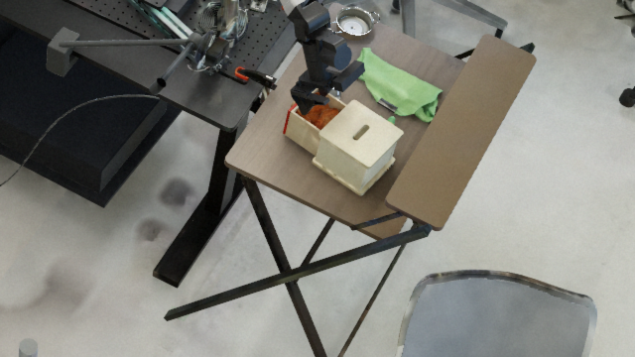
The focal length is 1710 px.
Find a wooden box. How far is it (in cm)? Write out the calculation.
Location: (366, 134)
Endpoints: (319, 168), (362, 104)
Span in pixels = √((362 - 319)² + (168 - 104)²) = 77 px
Physical span ≈ 18.4 cm
Distance from the camera = focal length × physical span / span in pixels = 1710 × 18.4 / 77 = 408.6 cm
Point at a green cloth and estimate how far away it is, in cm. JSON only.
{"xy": [403, 98], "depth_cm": 421.3}
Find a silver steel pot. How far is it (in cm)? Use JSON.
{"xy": [349, 23], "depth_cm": 437.0}
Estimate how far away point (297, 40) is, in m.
4.307
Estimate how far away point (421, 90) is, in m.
4.246
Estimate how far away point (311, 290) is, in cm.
471.0
